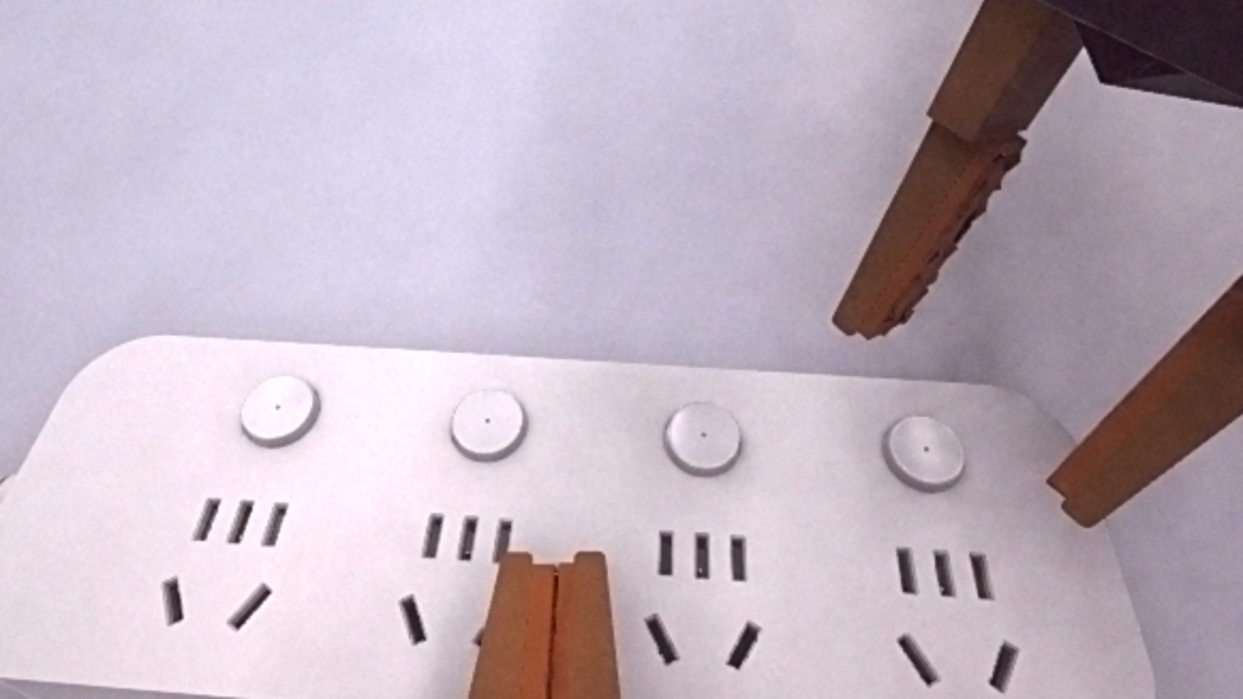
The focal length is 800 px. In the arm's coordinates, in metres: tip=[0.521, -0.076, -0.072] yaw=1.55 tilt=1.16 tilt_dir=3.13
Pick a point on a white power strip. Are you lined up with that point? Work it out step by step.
White power strip: pixel (921, 623)
Going straight down, the gripper lands at: (563, 639)
Offset right in the picture ≈ 0.060 m
Offset up in the picture ≈ 0.003 m
Picture right, in the arm's axes = (cos(yaw), sin(yaw)) = (cos(1.55), sin(1.55)) = (0.021, 1.000)
Picture up, in the arm's axes = (-sin(yaw), cos(yaw)) = (-1.000, 0.021)
Move = offset right * picture right + offset up * picture up = 0.060 * (0.021, 1.000) + 0.003 * (-1.000, 0.021) = (-0.002, 0.060) m
New position = tip + move = (0.521, -0.076) + (-0.002, 0.060) = (0.519, -0.016) m
Length of the move = sqrt((-0.002)^2 + 0.060^2) = 0.060 m
Lined up (within 0.02 m)? 0.060 >= 0.02, so no
